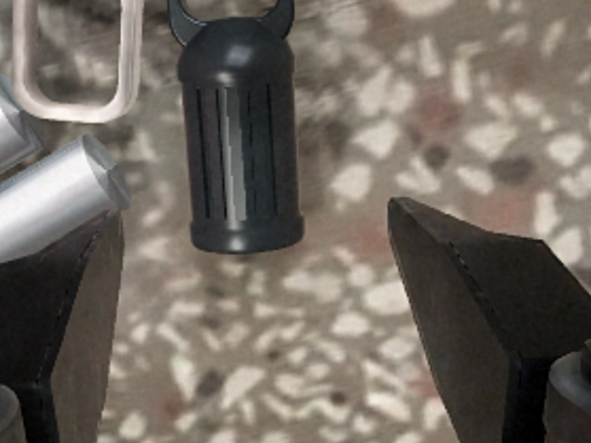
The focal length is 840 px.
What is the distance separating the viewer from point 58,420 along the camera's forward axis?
0.08 m

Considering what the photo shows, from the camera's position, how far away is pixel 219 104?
0.18 meters

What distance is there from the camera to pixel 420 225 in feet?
0.38

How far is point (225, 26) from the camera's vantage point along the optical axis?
7.12 inches

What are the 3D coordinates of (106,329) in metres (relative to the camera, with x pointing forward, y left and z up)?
(0.114, 0.026, -0.015)

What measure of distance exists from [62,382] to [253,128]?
4.13 inches

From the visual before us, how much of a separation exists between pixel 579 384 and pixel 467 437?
0.03 metres

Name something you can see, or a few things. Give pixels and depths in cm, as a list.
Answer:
- black end cap (255,92): 17.9 cm

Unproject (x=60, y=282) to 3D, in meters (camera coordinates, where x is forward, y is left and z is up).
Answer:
(0.096, 0.028, -0.007)

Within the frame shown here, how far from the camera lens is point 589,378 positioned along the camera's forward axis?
7.5 centimetres

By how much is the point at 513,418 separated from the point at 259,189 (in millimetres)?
107

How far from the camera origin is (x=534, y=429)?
0.279ft

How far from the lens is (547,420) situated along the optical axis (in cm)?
7.8

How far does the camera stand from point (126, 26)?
0.18 m
